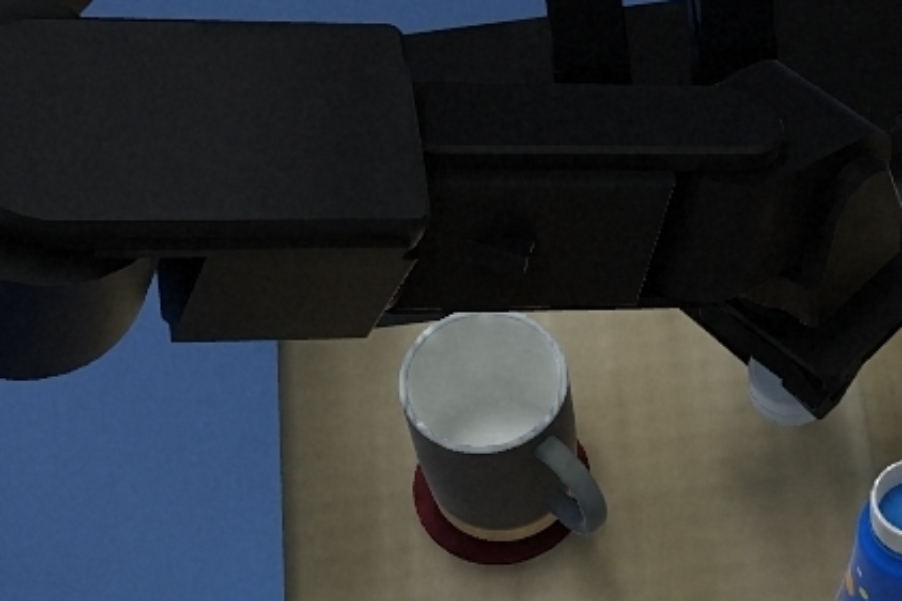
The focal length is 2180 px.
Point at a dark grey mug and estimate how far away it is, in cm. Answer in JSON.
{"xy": [496, 469], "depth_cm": 102.5}
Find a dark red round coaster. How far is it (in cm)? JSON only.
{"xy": [554, 535], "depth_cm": 109.8}
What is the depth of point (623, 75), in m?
1.413
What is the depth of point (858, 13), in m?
1.839
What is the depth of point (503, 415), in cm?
111.4
